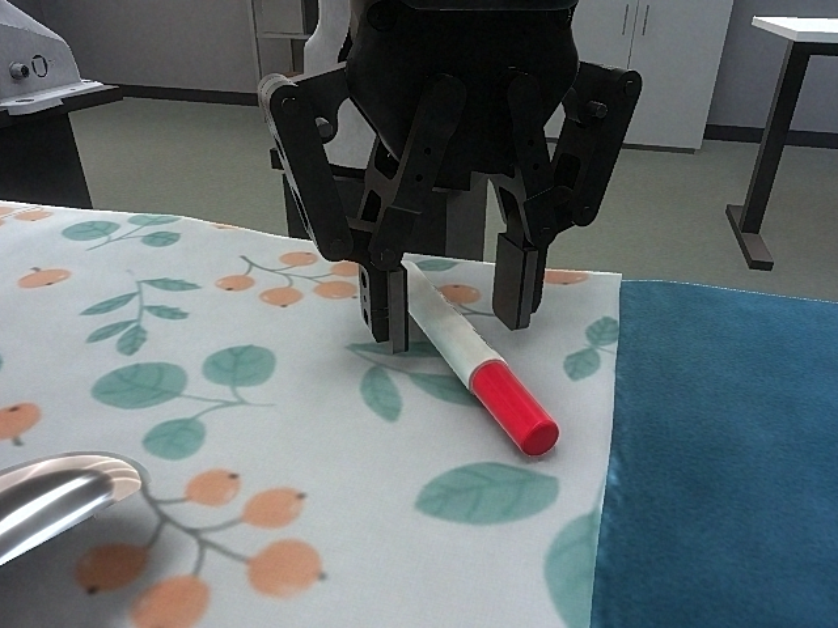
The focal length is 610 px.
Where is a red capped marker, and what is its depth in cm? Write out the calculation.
Pixel: (447, 340)
Edge pixels: (428, 337), (458, 311)
Apparent size = √((458 - 428)² + (337 - 311)²) = 40 px
Actual size ≈ 1.7 cm
Depth = focal length × actual size / apparent size = 610 × 1.7 / 40 = 25.9 cm
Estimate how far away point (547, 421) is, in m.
0.199
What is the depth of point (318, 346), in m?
0.266
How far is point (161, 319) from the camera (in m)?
0.284
